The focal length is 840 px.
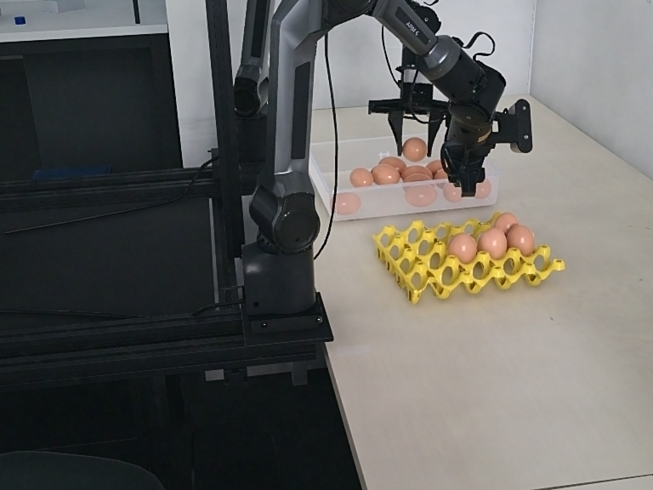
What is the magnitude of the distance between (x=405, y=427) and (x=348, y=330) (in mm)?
220

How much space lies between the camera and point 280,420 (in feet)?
7.135

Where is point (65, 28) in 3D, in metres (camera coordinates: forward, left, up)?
(1.960, 0.609, 0.506)

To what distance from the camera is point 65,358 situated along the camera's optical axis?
3.443ft

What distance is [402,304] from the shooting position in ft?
3.865

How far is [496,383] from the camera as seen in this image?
99.9 cm

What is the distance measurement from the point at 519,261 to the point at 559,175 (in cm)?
47.3

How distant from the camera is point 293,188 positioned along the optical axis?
997 millimetres

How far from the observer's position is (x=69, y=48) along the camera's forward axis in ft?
6.484

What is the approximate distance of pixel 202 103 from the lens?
2.024 metres

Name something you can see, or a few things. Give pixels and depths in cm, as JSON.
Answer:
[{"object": "brown egg", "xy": [413, 151], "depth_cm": 139.5}, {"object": "yellow egg tray", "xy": [528, 269], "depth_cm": 117.1}]

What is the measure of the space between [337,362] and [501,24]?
1291mm

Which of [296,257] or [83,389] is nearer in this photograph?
[296,257]

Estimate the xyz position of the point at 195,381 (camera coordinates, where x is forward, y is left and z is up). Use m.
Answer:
(2.349, 0.365, -0.382)

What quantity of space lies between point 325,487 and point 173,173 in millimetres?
815

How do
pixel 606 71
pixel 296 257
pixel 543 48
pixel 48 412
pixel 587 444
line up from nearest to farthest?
pixel 587 444, pixel 296 257, pixel 48 412, pixel 606 71, pixel 543 48

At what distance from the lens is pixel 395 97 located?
209.4 centimetres

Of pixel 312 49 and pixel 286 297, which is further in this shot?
pixel 286 297
